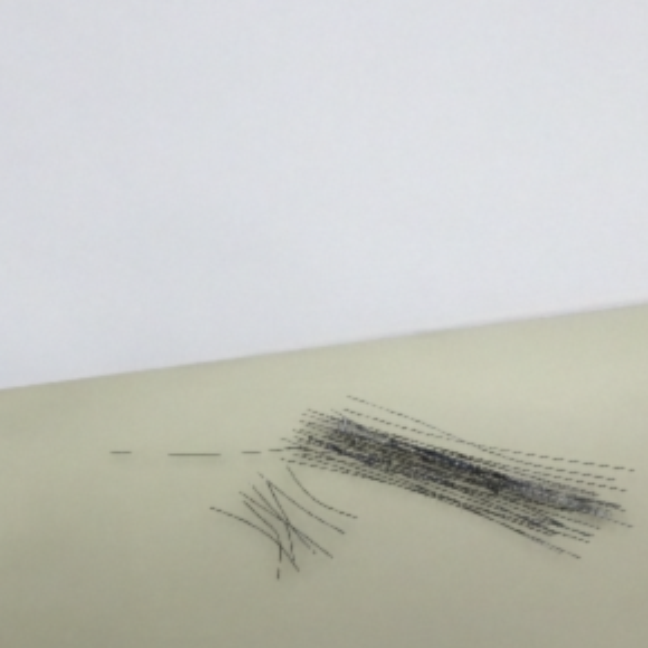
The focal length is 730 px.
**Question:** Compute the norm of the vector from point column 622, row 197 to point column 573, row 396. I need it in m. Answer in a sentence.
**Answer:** The segment joining point column 622, row 197 and point column 573, row 396 has a length of 0.235 m.

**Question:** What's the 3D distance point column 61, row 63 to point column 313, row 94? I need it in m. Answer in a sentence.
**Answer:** The segment joining point column 61, row 63 and point column 313, row 94 has a length of 0.220 m.

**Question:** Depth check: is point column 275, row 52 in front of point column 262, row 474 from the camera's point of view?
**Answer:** No.

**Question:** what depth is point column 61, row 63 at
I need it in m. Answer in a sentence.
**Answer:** The distance between the lens and point column 61, row 63 is 0.663 m.

